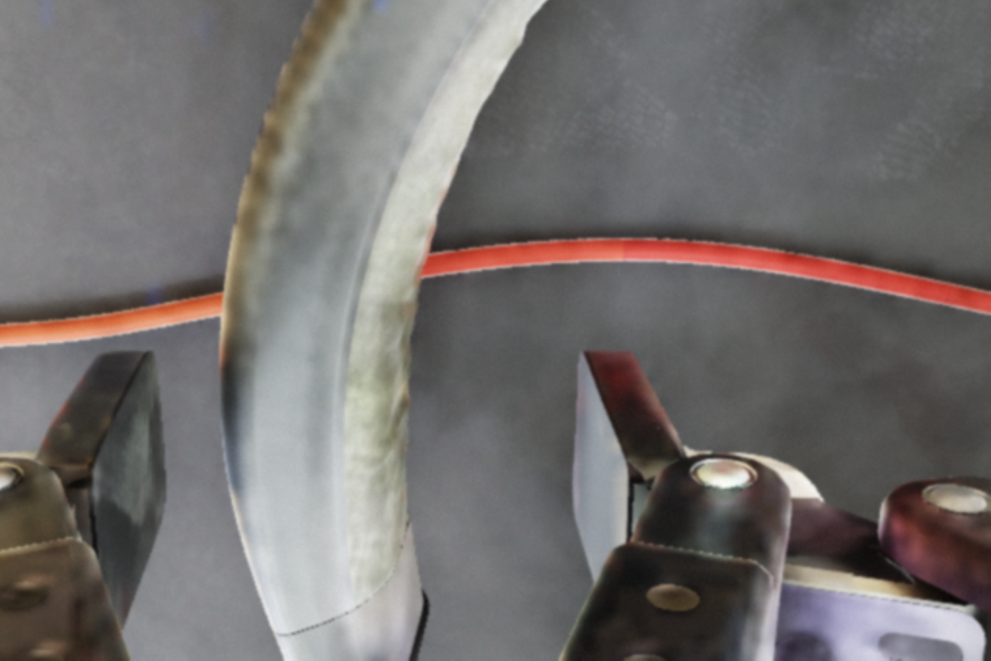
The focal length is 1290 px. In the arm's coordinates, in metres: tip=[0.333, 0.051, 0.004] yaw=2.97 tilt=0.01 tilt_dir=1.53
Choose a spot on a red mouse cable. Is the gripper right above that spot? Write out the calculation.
Red mouse cable: pixel (936, 290)
Where the gripper would land: (369, 353)
Gap right in the picture: about 0.086 m
Gap up in the picture: about 0.005 m
Picture right, in the arm's axes = (cos(yaw), sin(yaw)) = (cos(2.97), sin(2.97)) = (-0.985, 0.171)
Picture up, in the arm's axes = (-sin(yaw), cos(yaw)) = (-0.171, -0.985)
Move = gap right * picture right + gap up * picture up = 0.086 * (-0.985, 0.171) + 0.005 * (-0.171, -0.985) = (-0.086, 0.010) m
New position = tip + move = (0.333, 0.051) + (-0.086, 0.010) = (0.247, 0.061) m
Distance to move = sqrt((-0.086)^2 + 0.010^2) = 0.087 m
Lined up (within 0.02 m)? 0.087 >= 0.02, so no
